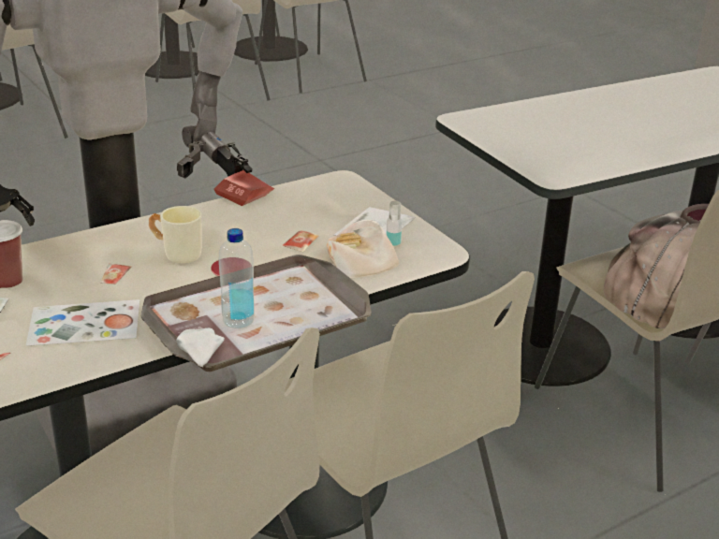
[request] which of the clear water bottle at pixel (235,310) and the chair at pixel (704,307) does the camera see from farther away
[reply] The chair.
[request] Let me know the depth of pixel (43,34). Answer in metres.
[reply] 2.27 meters.
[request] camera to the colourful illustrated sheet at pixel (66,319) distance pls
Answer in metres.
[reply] 2.07 meters.
